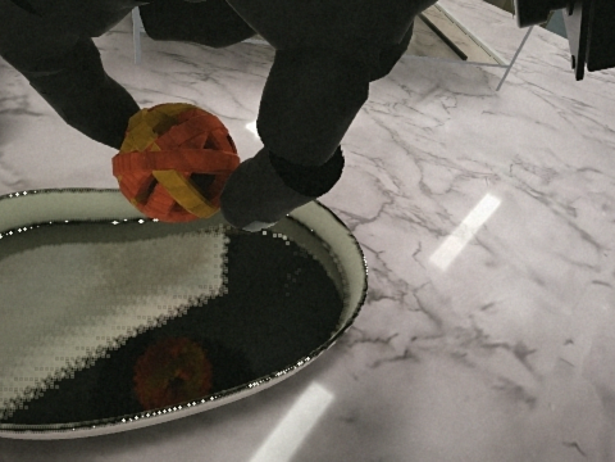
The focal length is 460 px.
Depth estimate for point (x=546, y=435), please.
around 20.5cm

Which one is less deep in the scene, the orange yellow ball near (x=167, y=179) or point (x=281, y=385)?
the orange yellow ball near (x=167, y=179)

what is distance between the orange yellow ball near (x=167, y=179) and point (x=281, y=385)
around 10.4cm

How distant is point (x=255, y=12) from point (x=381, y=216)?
around 19.9cm

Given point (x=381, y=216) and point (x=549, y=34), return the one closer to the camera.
point (x=381, y=216)

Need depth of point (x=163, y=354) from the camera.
around 19.3cm

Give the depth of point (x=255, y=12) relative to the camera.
around 10.3cm

